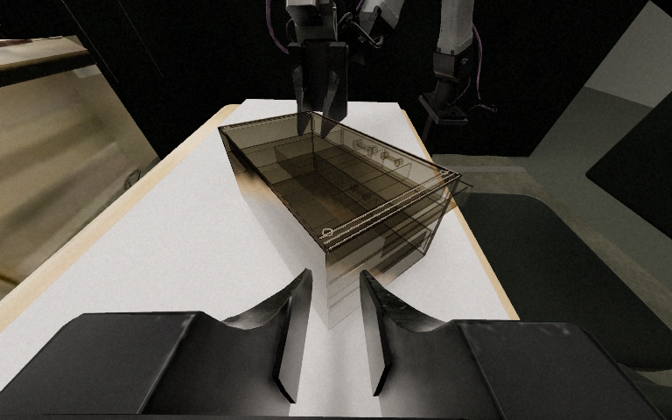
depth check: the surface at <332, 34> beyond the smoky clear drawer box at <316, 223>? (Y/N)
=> Y.
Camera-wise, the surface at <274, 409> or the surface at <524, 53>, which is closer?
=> The surface at <274, 409>.
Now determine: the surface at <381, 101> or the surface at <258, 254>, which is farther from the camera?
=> The surface at <381, 101>.
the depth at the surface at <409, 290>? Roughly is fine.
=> ~24 centimeters.
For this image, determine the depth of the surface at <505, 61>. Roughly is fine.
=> ~132 centimeters.
